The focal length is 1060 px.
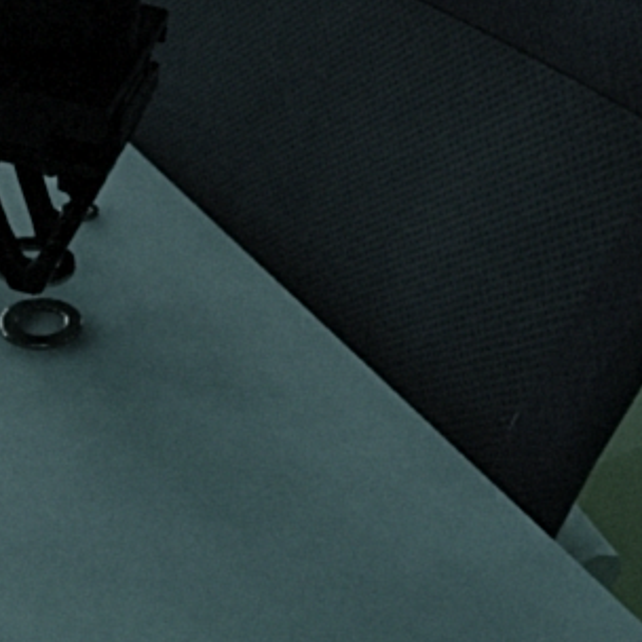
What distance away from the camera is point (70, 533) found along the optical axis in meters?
0.356

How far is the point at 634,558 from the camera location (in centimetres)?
143.7

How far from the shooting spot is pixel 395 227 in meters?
0.498

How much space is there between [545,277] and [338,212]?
127 millimetres

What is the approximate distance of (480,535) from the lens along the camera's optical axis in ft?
1.262

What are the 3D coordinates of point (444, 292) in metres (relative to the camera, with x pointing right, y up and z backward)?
(0.053, 0.012, -0.476)

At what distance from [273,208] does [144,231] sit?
0.073 meters

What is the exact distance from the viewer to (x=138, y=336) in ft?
1.485

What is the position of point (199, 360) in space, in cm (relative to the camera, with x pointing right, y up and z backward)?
(-5.1, -1.7, -44.5)

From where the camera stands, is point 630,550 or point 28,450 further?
point 630,550

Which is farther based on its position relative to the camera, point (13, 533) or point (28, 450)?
point (28, 450)

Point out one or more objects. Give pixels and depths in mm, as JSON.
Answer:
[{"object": "large silver washer", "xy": [22, 307], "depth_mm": 453}]

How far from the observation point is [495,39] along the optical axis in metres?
0.459

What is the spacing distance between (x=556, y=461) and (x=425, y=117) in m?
0.165

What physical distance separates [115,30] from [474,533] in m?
0.216

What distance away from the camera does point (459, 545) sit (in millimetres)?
379

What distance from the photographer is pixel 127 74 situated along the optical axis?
0.361m

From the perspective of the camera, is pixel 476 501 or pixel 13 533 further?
pixel 476 501
